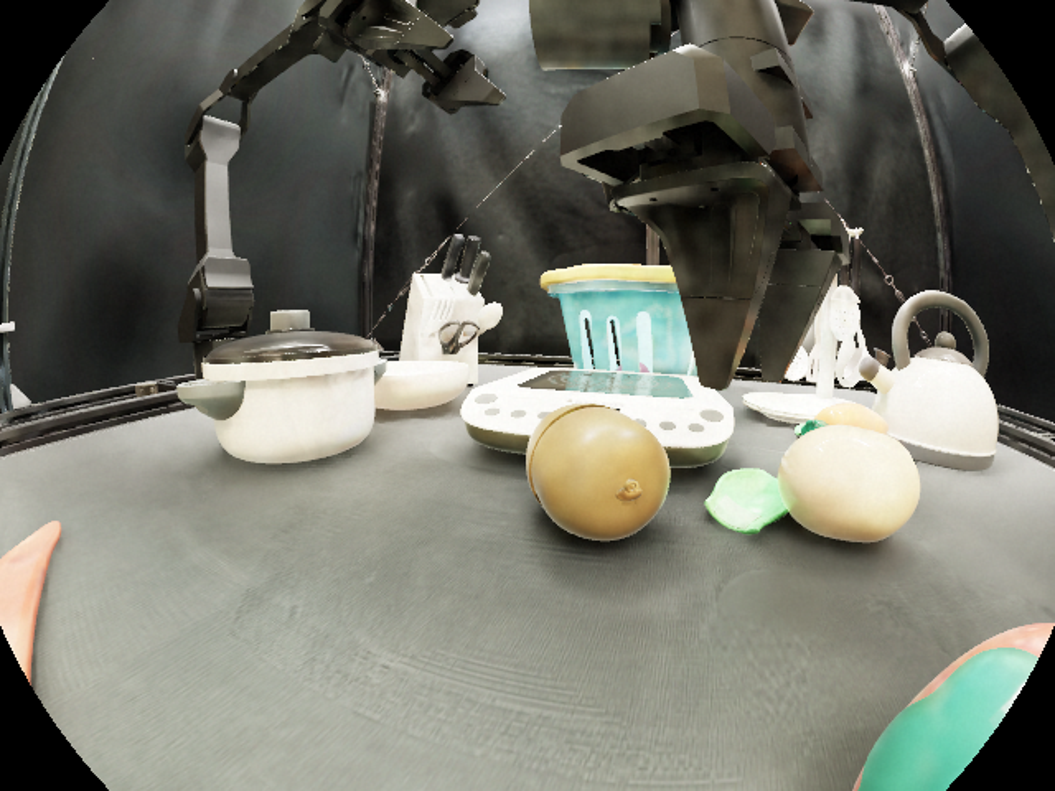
Before I do anything, I need to know how wide the brown kiwi located at column 590, row 486 is.
(1) 3.1 inches (2) 1.8 inches
(2) 1.8 inches
Estimate how far the dark pot lid located at column 284, row 343 lies from the white bowl located at column 436, row 384 in the physical scene.
(1) 11.7 inches (2) 5.6 inches (3) 2.7 inches
(2) 5.6 inches
